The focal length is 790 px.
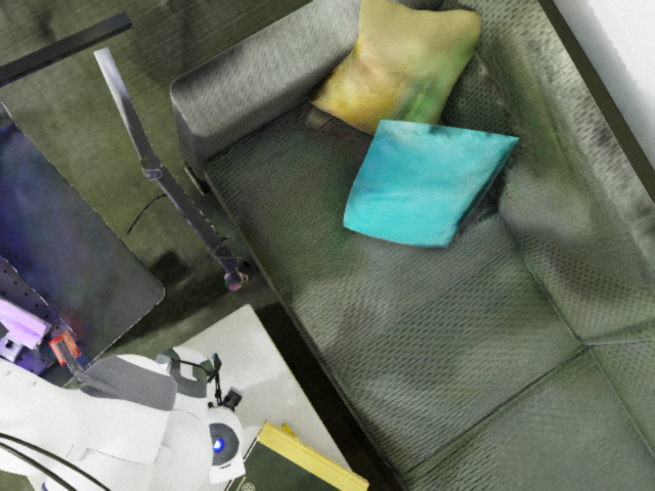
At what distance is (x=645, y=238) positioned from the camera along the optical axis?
1.470m

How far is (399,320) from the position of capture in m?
1.726

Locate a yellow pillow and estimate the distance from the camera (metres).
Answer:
(393,61), 1.548 metres

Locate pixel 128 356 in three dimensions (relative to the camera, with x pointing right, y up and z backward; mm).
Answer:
(-235, -131, -928)

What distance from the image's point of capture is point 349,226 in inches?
64.54

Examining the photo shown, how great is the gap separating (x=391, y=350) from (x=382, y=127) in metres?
0.520

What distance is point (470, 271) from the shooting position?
1.759m

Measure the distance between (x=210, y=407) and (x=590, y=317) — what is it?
2.718 ft

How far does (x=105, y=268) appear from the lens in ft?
4.413

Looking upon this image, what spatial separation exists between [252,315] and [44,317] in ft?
1.546

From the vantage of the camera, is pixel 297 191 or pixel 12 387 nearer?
pixel 12 387

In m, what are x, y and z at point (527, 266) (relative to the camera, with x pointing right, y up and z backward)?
(0.455, -0.048, -1.790)

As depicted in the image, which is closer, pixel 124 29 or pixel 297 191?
pixel 124 29

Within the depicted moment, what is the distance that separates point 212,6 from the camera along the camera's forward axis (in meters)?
2.173

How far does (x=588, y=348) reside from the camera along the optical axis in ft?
6.051

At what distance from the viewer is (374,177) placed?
60.79 inches

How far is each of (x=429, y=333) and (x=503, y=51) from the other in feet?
2.048

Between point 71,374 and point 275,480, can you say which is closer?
point 71,374

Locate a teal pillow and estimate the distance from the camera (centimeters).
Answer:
(419, 179), 155.0 centimeters
